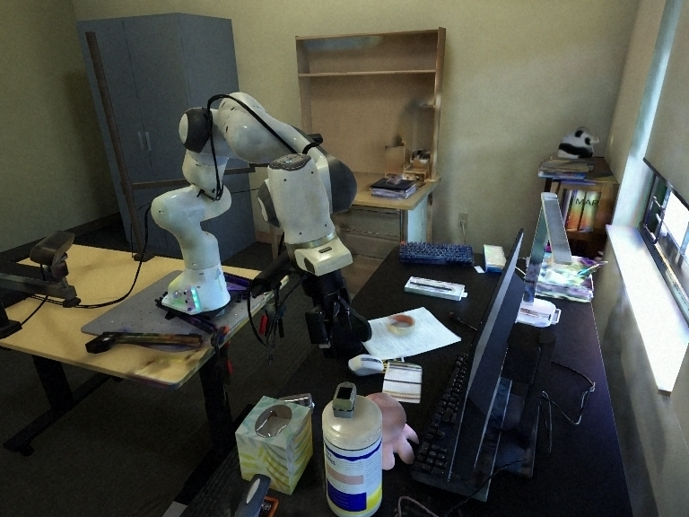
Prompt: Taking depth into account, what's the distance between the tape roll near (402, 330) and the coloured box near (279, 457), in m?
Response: 0.6 m

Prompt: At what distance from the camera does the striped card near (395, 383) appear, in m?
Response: 1.2 m

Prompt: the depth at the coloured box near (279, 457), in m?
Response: 0.8 m

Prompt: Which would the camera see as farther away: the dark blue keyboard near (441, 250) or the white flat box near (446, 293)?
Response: the dark blue keyboard

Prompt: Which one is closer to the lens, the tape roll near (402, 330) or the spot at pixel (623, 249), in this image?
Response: the tape roll near (402, 330)

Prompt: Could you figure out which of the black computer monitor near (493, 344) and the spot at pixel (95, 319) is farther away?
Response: the spot at pixel (95, 319)

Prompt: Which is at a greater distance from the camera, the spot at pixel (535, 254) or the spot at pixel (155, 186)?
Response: the spot at pixel (155, 186)

